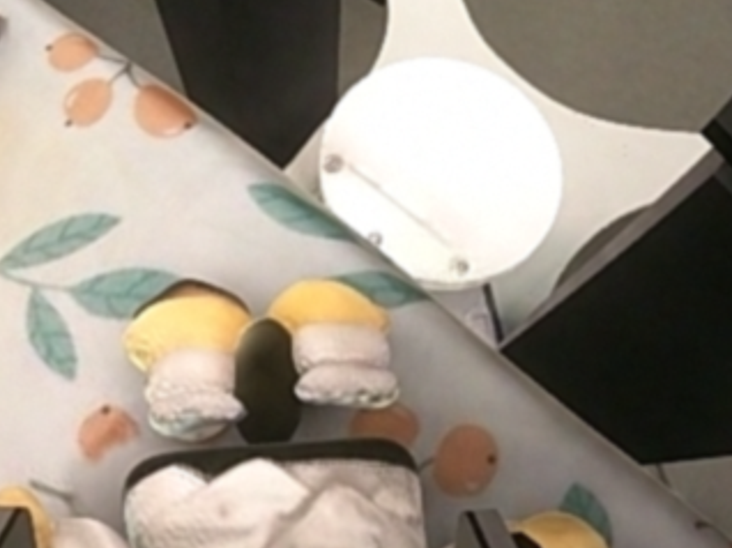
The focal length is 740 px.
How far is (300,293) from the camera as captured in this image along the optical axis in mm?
212

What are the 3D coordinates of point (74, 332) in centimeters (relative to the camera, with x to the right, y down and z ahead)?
(-9.8, 2.0, 23.7)

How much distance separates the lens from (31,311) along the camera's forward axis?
0.781ft

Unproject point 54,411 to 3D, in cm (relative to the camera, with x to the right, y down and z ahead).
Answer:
(-10.4, 4.6, 23.0)

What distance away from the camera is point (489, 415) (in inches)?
9.31

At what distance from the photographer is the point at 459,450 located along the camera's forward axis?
0.23 meters

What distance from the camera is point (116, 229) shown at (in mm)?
248

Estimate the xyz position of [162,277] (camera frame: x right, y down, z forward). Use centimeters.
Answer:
(-6.8, 0.1, 24.3)

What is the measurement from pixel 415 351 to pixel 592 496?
0.253 ft

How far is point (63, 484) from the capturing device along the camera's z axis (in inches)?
8.77

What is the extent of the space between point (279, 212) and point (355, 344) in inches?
2.73

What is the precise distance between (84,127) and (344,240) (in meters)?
0.10

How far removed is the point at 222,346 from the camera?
0.657 ft

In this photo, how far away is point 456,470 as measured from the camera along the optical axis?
23.1cm

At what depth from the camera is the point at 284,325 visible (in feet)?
0.68
